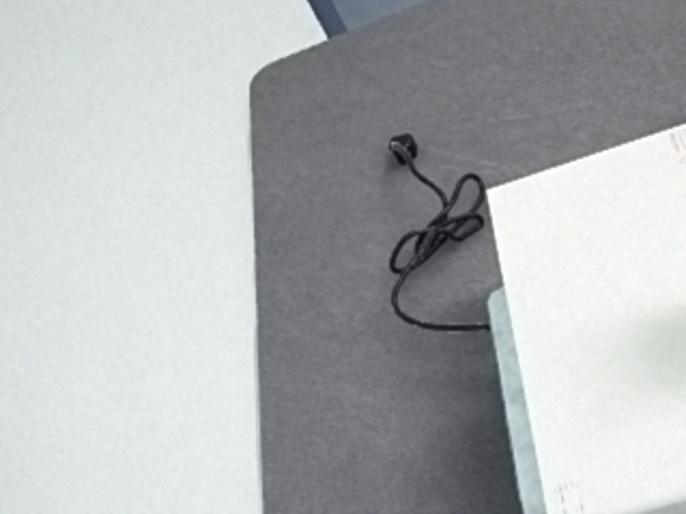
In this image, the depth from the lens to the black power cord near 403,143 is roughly 126 centimeters.
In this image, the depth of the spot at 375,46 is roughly 148 centimeters.
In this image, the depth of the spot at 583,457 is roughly 65 centimeters.
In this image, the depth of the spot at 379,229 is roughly 121 centimeters.
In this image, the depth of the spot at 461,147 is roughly 125 centimeters.
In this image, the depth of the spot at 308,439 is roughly 104 centimeters.
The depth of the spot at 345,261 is 120 centimeters.
